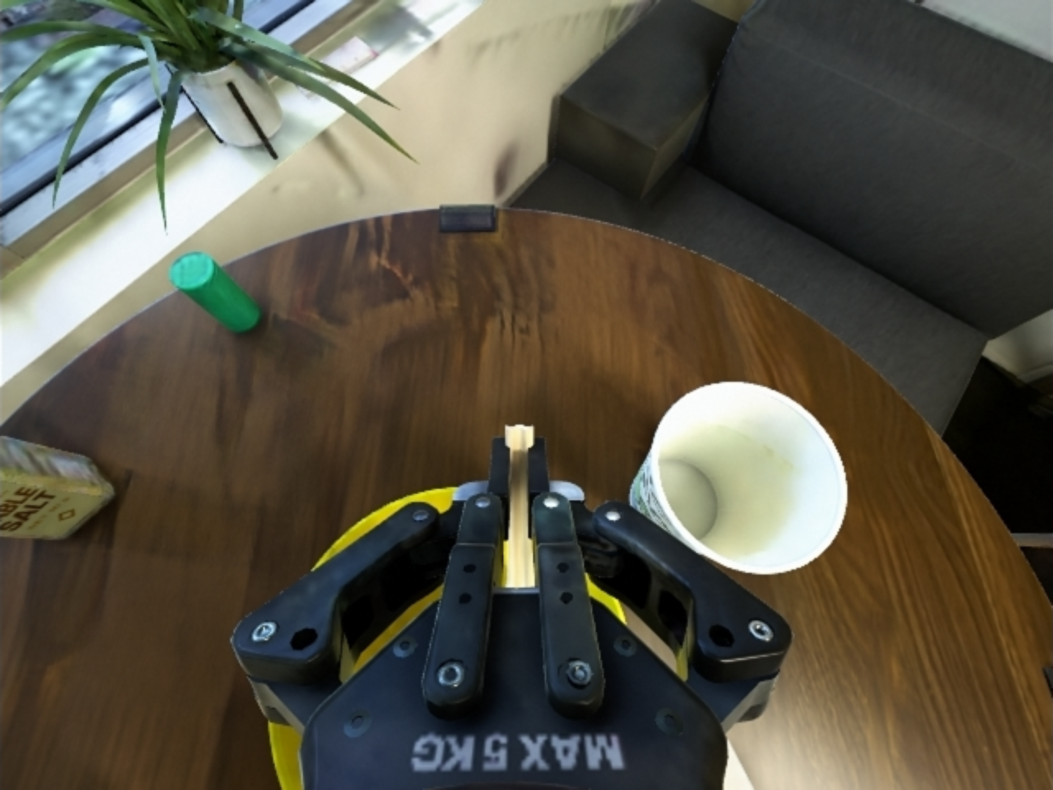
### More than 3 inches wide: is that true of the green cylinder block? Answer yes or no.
no

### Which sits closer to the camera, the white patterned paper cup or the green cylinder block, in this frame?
the white patterned paper cup

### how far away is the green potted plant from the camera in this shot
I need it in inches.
roughly 23.5 inches

